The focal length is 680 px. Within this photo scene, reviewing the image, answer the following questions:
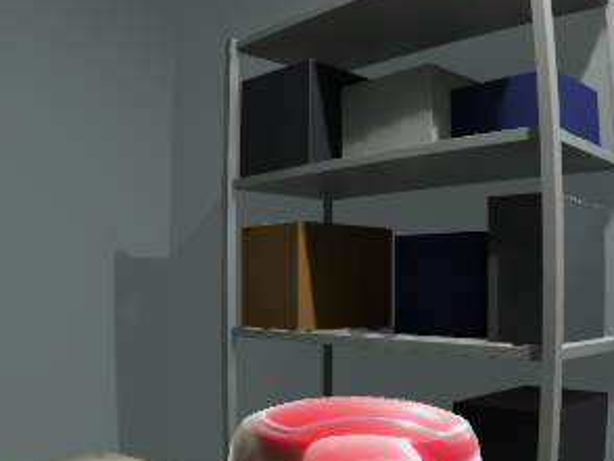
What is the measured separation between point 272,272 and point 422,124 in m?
0.57

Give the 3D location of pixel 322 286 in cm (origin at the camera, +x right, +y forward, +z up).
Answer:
(4.1, 176.8, -14.7)

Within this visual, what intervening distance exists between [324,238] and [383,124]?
1.140ft

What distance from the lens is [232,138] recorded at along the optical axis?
1.95 meters

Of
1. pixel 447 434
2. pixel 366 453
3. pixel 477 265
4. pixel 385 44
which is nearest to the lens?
pixel 366 453

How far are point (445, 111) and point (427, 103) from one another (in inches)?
2.17

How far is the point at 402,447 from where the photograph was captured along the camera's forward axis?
0.18 metres

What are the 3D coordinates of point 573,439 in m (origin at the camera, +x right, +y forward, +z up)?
(0.560, 1.299, -0.428)

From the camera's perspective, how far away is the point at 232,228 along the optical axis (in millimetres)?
1926

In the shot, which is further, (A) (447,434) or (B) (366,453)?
(A) (447,434)

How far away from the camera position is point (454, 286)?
1.48 metres

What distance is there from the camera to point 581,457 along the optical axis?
1.33m

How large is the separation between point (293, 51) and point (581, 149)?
977 mm

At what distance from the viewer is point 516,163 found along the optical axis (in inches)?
58.69

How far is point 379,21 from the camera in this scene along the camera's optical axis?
1.75 m

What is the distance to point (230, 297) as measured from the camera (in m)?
1.91

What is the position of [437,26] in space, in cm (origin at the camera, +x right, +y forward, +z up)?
(34.7, 175.9, 55.7)

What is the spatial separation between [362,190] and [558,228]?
33.86 inches

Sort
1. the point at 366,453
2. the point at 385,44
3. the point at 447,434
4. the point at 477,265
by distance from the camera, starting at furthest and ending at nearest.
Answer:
the point at 385,44
the point at 477,265
the point at 447,434
the point at 366,453

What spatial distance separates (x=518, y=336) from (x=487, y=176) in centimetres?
53.0

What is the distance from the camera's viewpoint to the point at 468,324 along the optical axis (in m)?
1.44
